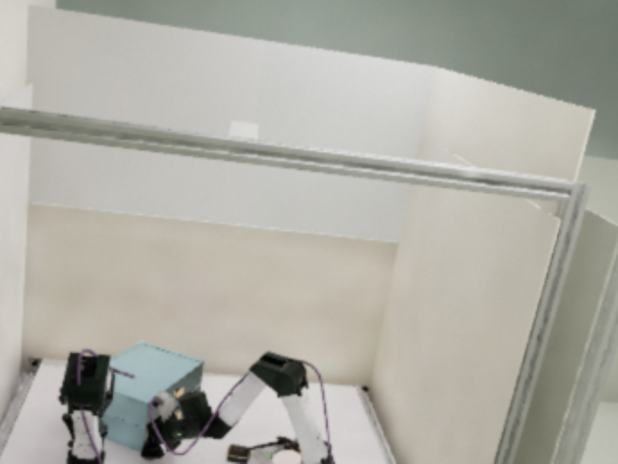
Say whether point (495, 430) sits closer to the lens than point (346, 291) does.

Yes.

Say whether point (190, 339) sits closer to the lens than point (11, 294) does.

No.

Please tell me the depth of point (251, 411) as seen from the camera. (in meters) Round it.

2.4

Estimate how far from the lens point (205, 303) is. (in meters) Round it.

2.5

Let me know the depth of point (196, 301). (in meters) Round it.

2.5

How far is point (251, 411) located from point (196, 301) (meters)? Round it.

0.4

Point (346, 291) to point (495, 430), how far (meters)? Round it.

1.0

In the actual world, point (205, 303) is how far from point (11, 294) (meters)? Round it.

0.6

